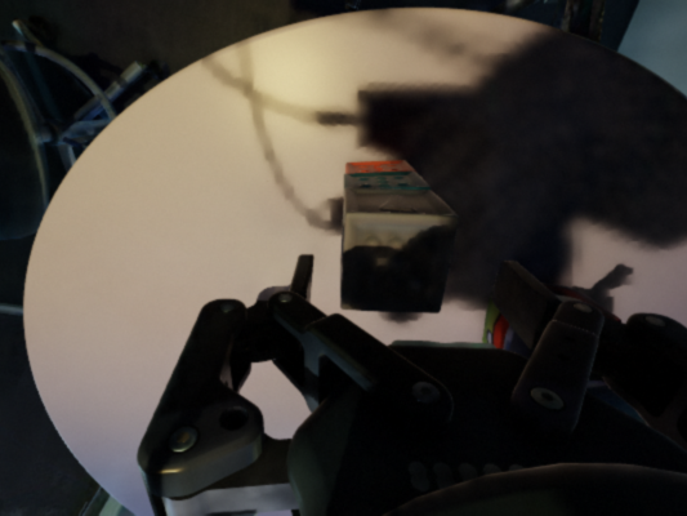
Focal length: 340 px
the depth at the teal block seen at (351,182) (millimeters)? 231
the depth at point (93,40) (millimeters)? 1154
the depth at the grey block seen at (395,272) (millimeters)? 175
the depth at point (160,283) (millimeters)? 359
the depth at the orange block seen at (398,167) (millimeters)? 287
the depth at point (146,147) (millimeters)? 299
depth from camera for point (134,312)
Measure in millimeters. 376
